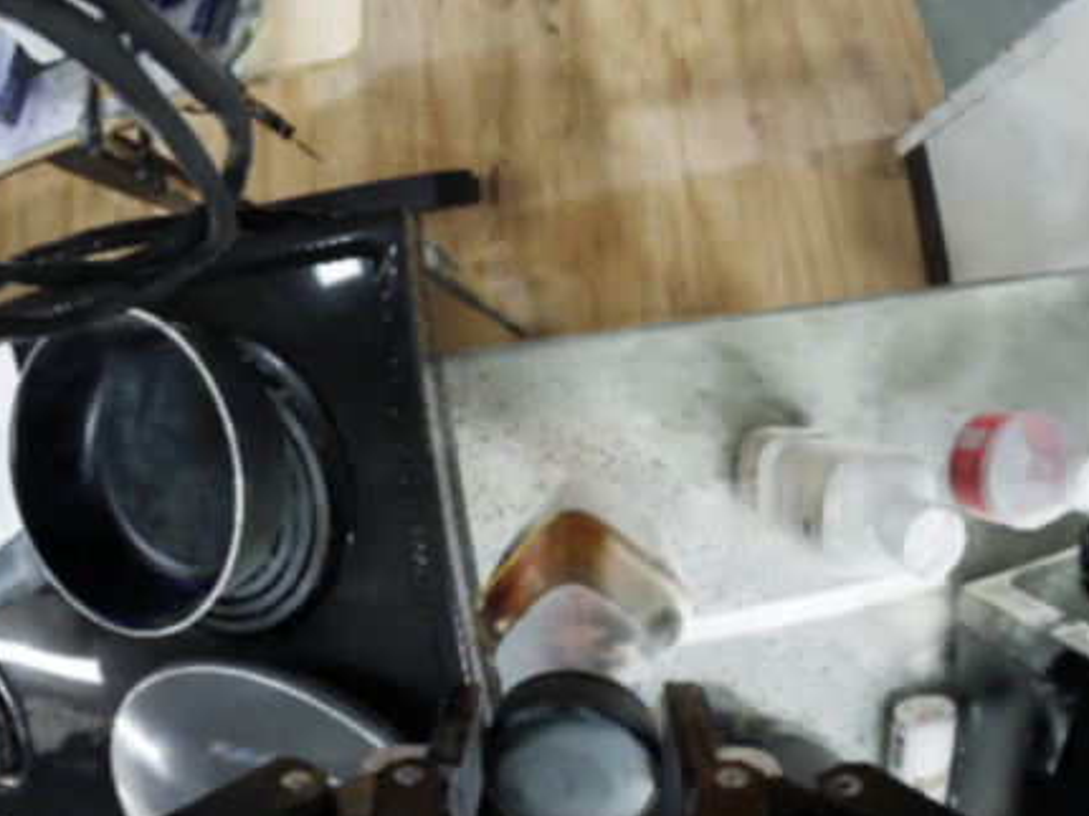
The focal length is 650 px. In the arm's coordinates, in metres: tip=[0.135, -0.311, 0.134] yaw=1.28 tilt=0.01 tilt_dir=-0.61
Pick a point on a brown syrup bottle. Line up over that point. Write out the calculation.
Brown syrup bottle: pixel (553, 609)
Going straight down, the gripper lands at: (575, 641)
Offset right in the picture: about -0.006 m
Offset up in the picture: about 0.014 m
Picture right, in the arm's axes = (cos(yaw), sin(yaw)) = (cos(1.28), sin(1.28)) = (0.287, 0.958)
Picture up, in the arm's axes = (-sin(yaw), cos(yaw)) = (-0.958, 0.287)
Move = offset right * picture right + offset up * picture up = -0.006 * (0.287, 0.958) + 0.014 * (-0.958, 0.287) = (-0.015, -0.002) m
Goal = tip + move = (0.135, -0.311) + (-0.015, -0.002) = (0.120, -0.313) m
Distance to move = sqrt((-0.015)^2 + (-0.002)^2) = 0.015 m
Already lined up (within 0.02 m)? 0.015 < 0.02, so yes
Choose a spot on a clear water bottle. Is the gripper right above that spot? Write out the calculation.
Clear water bottle: pixel (988, 482)
Going straight down, the gripper lands at: (575, 641)
Offset right in the picture: about 0.216 m
Offset up in the picture: about 0.020 m
Picture right, in the arm's axes = (cos(yaw), sin(yaw)) = (cos(1.28), sin(1.28)) = (0.287, 0.958)
Picture up, in the arm's axes = (-sin(yaw), cos(yaw)) = (-0.958, 0.287)
Move = offset right * picture right + offset up * picture up = 0.216 * (0.287, 0.958) + 0.020 * (-0.958, 0.287) = (0.043, 0.213) m
Goal = tip + move = (0.135, -0.311) + (0.043, 0.213) = (0.178, -0.098) m
Distance to move = sqrt(0.043^2 + 0.213^2) = 0.217 m
Lined up (within 0.02 m)? 0.217 >= 0.02, so no
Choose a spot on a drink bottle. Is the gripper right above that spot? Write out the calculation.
Drink bottle: pixel (849, 487)
Going straight down, the gripper lands at: (575, 641)
Offset right in the picture: about 0.121 m
Offset up in the picture: about 0.028 m
Picture right, in the arm's axes = (cos(yaw), sin(yaw)) = (cos(1.28), sin(1.28)) = (0.287, 0.958)
Picture up, in the arm's axes = (-sin(yaw), cos(yaw)) = (-0.958, 0.287)
Move = offset right * picture right + offset up * picture up = 0.121 * (0.287, 0.958) + 0.028 * (-0.958, 0.287) = (0.008, 0.124) m
Goal = tip + move = (0.135, -0.311) + (0.008, 0.124) = (0.143, -0.187) m
Distance to move = sqrt(0.008^2 + 0.124^2) = 0.124 m
Lined up (within 0.02 m)? 0.124 >= 0.02, so no
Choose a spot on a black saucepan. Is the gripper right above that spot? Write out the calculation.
Black saucepan: pixel (178, 513)
Going straight down, the gripper lands at: (575, 641)
Offset right in the picture: about -0.275 m
Offset up in the picture: about -0.016 m (as if seen from straight overhead; perspective puts the point's pixel above the landing spot)
Picture right, in the arm's axes = (cos(yaw), sin(yaw)) = (cos(1.28), sin(1.28)) = (0.287, 0.958)
Picture up, in the arm's axes = (-sin(yaw), cos(yaw)) = (-0.958, 0.287)
Move = offset right * picture right + offset up * picture up = -0.275 * (0.287, 0.958) + (-0.016) * (-0.958, 0.287) = (-0.064, -0.268) m
Goal = tip + move = (0.135, -0.311) + (-0.064, -0.268) = (0.071, -0.579) m
Distance to move = sqrt((-0.064)^2 + (-0.268)^2) = 0.276 m
Lined up (within 0.02 m)? 0.276 >= 0.02, so no
